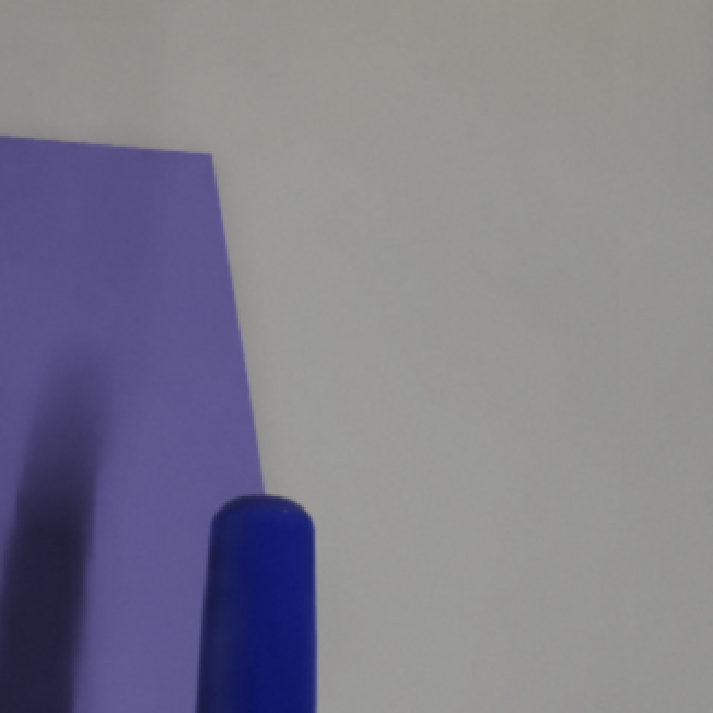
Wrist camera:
The range from the camera to pixel column 359, row 456 is 28.5 centimetres.
Pixel column 692, row 213 appears at a camera distance of 38.4 centimetres.
The distance between the lens and pixel column 458, row 471 is 29.8 centimetres.
Straight-line distance, pixel column 114, row 475 to pixel column 563, row 687: 13.6 centimetres.
